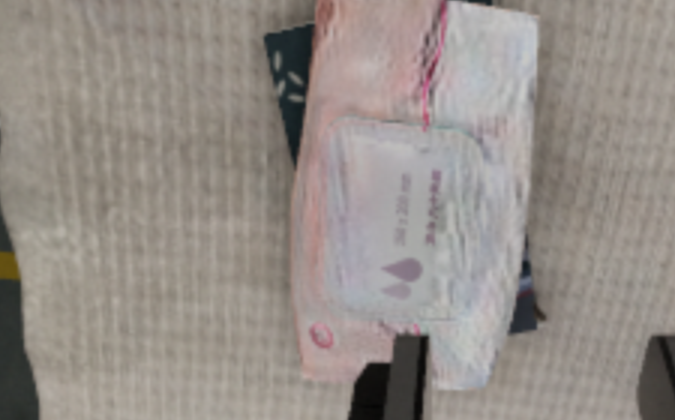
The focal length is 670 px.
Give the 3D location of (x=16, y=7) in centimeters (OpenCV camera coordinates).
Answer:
(-13.0, -8.3, 32.7)

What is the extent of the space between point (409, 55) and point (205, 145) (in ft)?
0.367

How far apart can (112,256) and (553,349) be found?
0.229 meters

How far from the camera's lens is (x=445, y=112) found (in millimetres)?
272

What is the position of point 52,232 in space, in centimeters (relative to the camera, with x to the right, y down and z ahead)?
(-13.3, 1.3, 36.0)

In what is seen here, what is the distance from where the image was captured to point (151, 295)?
36.4cm

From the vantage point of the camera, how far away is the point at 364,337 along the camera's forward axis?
1.025 feet

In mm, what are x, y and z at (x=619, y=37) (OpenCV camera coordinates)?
(125, -76, 288)

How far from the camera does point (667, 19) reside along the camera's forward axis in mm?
282

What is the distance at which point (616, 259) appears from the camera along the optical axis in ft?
1.050

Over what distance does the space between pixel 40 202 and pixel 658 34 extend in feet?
0.972

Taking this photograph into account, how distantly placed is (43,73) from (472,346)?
22.6 centimetres

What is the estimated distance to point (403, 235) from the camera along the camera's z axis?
28.8 centimetres

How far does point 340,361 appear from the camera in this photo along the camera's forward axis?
32.6 cm

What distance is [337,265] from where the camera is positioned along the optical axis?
29.7cm

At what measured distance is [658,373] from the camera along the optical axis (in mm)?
116
